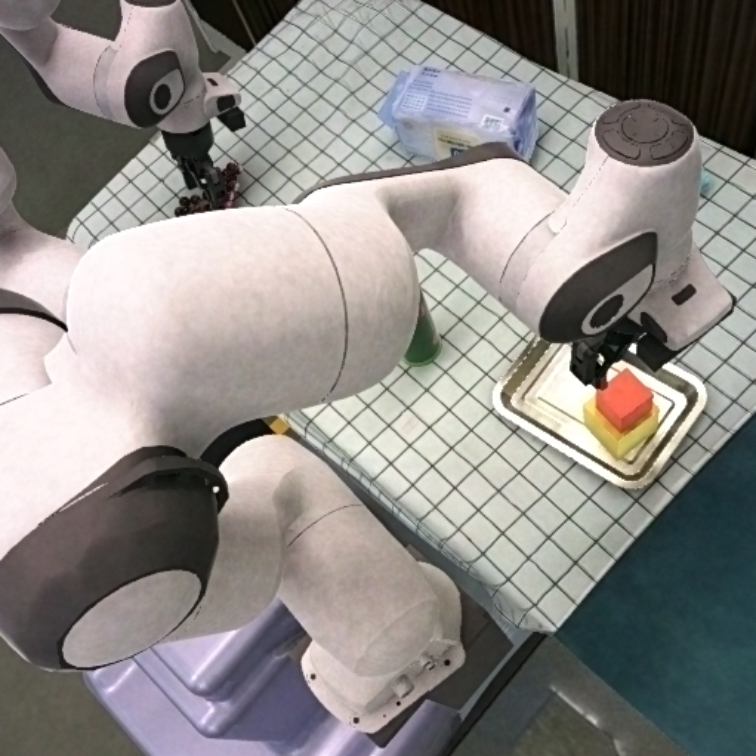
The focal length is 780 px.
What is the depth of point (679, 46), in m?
1.145
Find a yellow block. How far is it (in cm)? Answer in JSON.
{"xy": [613, 437], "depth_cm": 98.1}
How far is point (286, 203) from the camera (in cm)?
130.6
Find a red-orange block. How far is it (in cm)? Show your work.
Position in the image: (616, 401)
Edge pixels: (605, 418), (641, 381)
Span in pixels = sqrt((641 - 605)^2 + (418 - 381)^2) = 52 px
Actual span: about 6.5 cm
Distance = focal length * actual span / span in pixels = 780 * 6.5 / 52 = 97.5 cm
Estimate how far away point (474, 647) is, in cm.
108.8
